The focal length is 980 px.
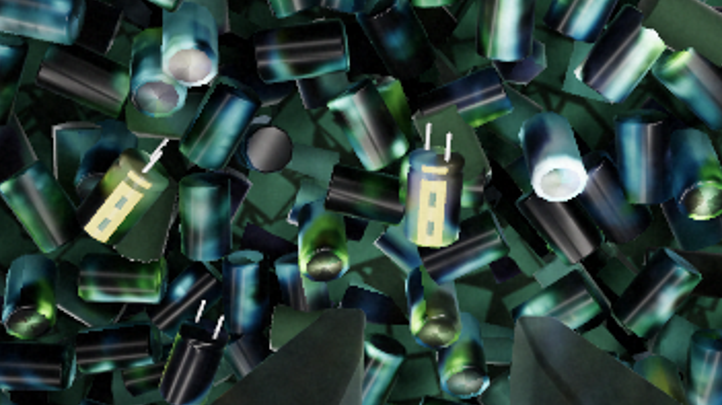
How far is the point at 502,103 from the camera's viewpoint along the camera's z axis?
149 millimetres

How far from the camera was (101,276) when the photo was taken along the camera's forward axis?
0.535 feet

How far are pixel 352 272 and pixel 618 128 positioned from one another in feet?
0.181

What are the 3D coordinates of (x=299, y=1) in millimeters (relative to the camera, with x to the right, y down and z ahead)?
(-9, -28, 137)

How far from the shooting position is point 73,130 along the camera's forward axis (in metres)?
0.160

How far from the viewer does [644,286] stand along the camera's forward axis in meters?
0.152

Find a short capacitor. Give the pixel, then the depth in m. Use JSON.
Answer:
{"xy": [428, 223], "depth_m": 0.143}

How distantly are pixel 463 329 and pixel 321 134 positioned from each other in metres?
0.041

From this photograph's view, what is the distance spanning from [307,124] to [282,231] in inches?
0.80

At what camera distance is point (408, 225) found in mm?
146

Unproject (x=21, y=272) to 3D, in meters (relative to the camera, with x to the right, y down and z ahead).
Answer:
(-0.057, 0.012, 0.167)

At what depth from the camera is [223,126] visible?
5.92 inches

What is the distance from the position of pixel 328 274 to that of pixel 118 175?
1.51 inches

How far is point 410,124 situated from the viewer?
0.541 feet

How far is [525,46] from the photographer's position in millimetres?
140
